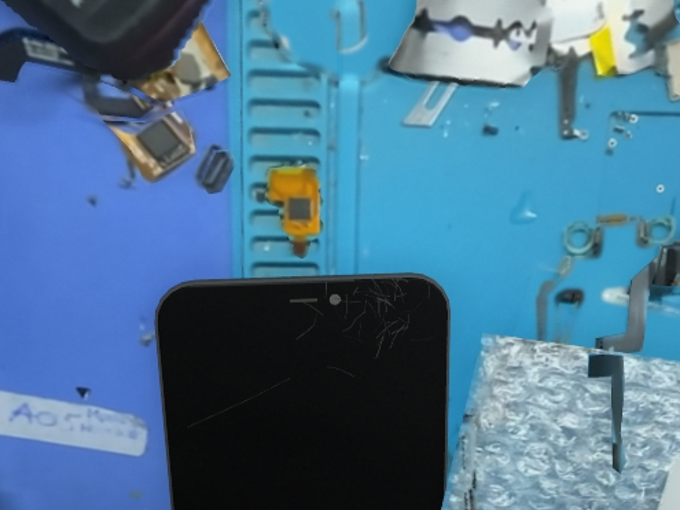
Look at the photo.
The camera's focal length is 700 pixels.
**Question:** So how far away from us is the small dark grey block near (225, 162) in this picture, in mm?
**Answer:** 164

**Question:** How far from the flex cable scrap near (153, 147) is the small dark grey block near (225, 162), in mm?
**Answer:** 17

**Question:** how far away is the orange flex circuit near (304, 208) from the camera in this shot
(Unit: mm)
**Answer:** 166

**Question:** What's the range from the camera to the flex cable scrap near (153, 147), in mm?
**Answer:** 163

**Question:** In this picture, how far from the camera is the black flex cable near (22, 47), in mm?
**Answer:** 156

